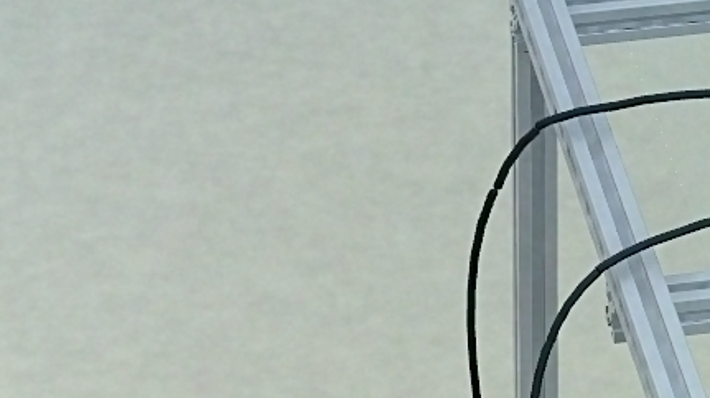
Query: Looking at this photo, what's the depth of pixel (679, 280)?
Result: 1.9 m
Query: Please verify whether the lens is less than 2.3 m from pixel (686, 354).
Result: yes
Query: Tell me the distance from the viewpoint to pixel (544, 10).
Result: 2.0 m
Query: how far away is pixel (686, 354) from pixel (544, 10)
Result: 0.3 m
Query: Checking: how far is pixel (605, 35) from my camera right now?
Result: 2.0 m
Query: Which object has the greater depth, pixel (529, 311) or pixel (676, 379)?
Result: pixel (529, 311)
